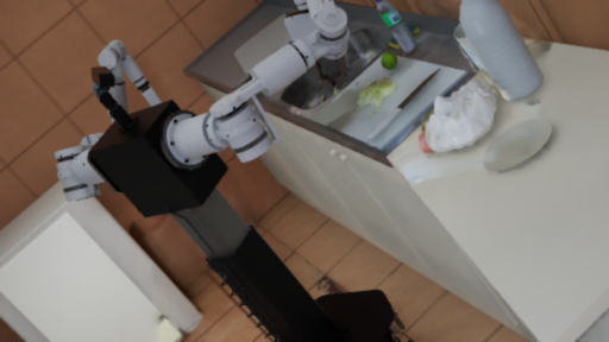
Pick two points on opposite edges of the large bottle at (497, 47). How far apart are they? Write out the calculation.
Physical span ~ 11.6 cm
Edges: (479, 58), (519, 34)
Span in the image = sqrt((519 - 479)**2 + (58 - 34)**2) = 47 px
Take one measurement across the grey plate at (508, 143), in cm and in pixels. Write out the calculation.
Physical span ~ 18.8 cm
Edges: (485, 166), (550, 122)
Span in the image = sqrt((550 - 485)**2 + (166 - 122)**2) = 78 px
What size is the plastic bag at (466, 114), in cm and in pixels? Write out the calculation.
Physical span ~ 22.9 cm
Edges: (418, 137), (495, 101)
Span in the image = sqrt((495 - 418)**2 + (137 - 101)**2) = 85 px
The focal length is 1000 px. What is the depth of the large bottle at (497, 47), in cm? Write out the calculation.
Distance from the camera = focal length * physical span / span in the image = 1000 * 11.6 / 47 = 246.8 cm
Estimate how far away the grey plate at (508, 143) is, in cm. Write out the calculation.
Distance from the camera = focal length * physical span / span in the image = 1000 * 18.8 / 78 = 241.0 cm
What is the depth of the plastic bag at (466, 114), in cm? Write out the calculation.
Distance from the camera = focal length * physical span / span in the image = 1000 * 22.9 / 85 = 269.4 cm
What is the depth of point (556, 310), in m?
1.920
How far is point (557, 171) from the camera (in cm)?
226.8
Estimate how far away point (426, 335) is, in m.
3.562
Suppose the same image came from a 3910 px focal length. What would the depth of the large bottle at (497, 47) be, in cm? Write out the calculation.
Distance from the camera = focal length * physical span / span in the image = 3910 * 11.6 / 47 = 965.0 cm
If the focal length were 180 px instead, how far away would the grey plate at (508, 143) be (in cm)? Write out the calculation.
Distance from the camera = focal length * physical span / span in the image = 180 * 18.8 / 78 = 43.4 cm
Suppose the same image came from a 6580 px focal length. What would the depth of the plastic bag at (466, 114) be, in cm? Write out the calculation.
Distance from the camera = focal length * physical span / span in the image = 6580 * 22.9 / 85 = 1772.7 cm
